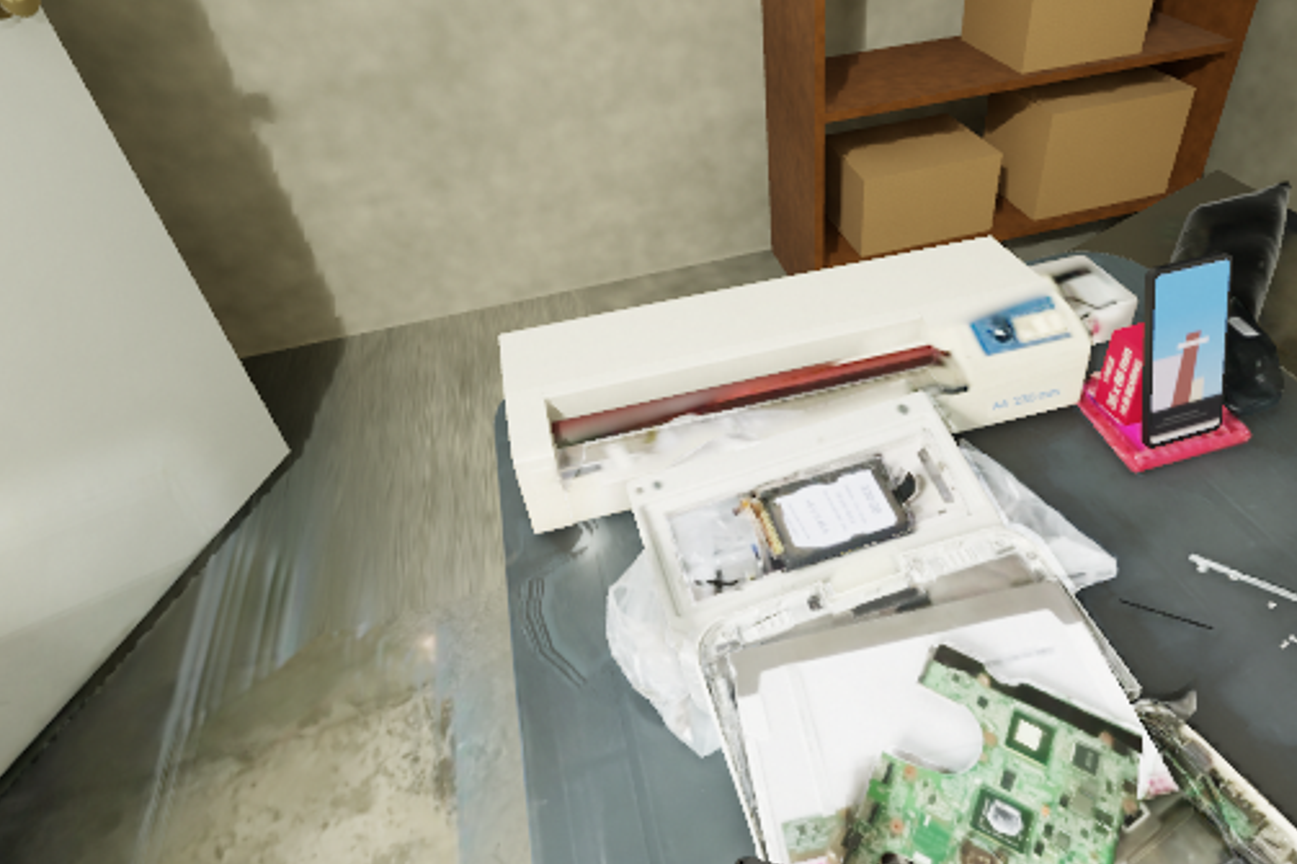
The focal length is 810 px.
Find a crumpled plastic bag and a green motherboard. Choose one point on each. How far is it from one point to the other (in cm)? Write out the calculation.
Crumpled plastic bag: at (643, 604), depth ≈ 57.9 cm
Green motherboard: at (1084, 782), depth ≈ 47.8 cm
Gap in the image plane ≈ 28.0 cm
Depth gap = 57.9 − 47.8 = 10.1 cm
Distance = √(gap in the image plane² + depth gap²) = √(28.0² + 10.1²) = 29.8 cm
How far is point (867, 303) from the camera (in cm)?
77.7
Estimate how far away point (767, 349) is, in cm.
73.3
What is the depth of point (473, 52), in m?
1.92
